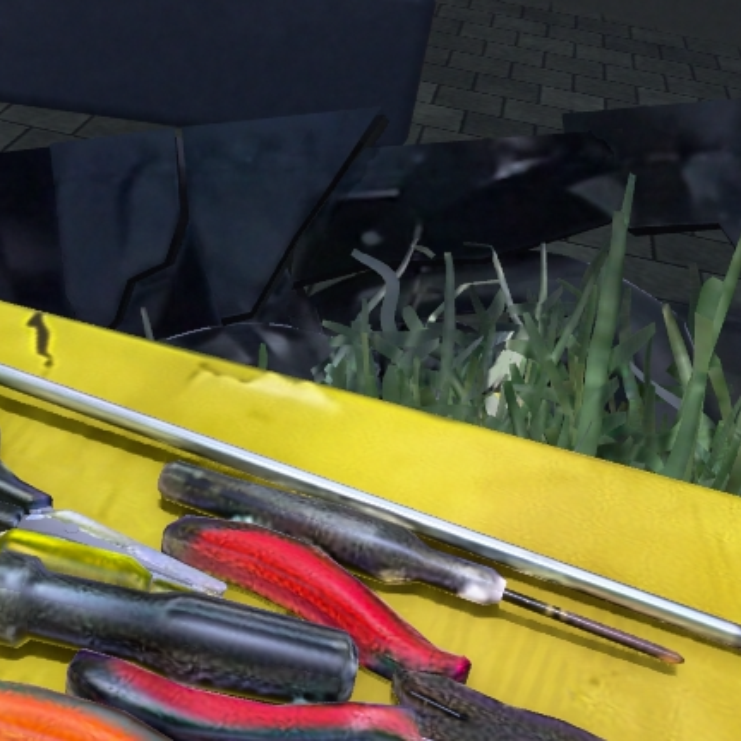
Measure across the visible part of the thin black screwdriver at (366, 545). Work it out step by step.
True span ≈ 13.5 cm
Edges: (159, 476), (634, 635)
Span in the image = √((634 - 159)² + (635 - 476)²) = 501 px
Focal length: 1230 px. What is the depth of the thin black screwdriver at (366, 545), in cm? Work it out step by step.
Depth = focal length · true span / span in the image = 1230 · 13.5 / 501 = 33.1 cm
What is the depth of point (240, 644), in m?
0.286
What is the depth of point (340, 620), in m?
0.311
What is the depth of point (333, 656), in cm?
28.6
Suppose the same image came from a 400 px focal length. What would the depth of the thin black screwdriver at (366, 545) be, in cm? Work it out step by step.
Depth = focal length · true span / span in the image = 400 · 13.5 / 501 = 10.8 cm
